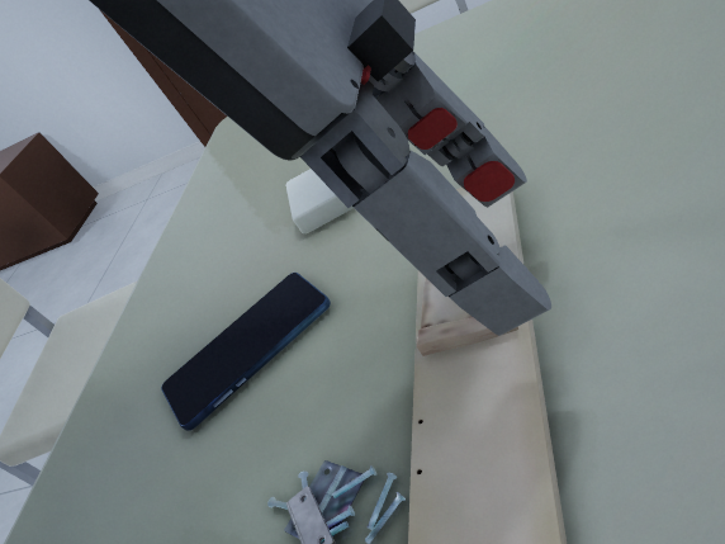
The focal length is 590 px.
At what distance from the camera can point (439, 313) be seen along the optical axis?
1.377 ft

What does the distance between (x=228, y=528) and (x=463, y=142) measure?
0.305 m

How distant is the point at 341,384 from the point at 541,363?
0.154m

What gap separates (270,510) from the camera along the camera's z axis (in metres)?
0.402

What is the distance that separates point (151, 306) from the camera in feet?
2.219

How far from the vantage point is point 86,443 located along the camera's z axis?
0.553 metres

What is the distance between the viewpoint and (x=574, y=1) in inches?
28.49

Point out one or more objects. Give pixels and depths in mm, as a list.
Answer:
- black phone (199, 391): 512 mm
- silver metal hinge (309, 515): 371 mm

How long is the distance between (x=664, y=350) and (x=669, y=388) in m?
0.027

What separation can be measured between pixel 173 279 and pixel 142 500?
288 mm

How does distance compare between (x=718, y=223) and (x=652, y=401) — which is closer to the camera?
(x=652, y=401)

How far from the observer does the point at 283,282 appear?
56.9 centimetres

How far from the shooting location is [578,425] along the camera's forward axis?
1.107 feet

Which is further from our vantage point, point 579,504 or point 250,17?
point 579,504

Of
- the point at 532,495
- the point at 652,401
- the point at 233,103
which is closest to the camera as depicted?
the point at 233,103

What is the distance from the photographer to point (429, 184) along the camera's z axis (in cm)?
28.1

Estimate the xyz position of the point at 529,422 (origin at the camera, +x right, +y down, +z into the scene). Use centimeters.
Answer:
(9.6, 8.7, 33.5)

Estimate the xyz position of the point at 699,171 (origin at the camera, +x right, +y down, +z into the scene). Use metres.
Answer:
(0.254, -0.076, 0.429)
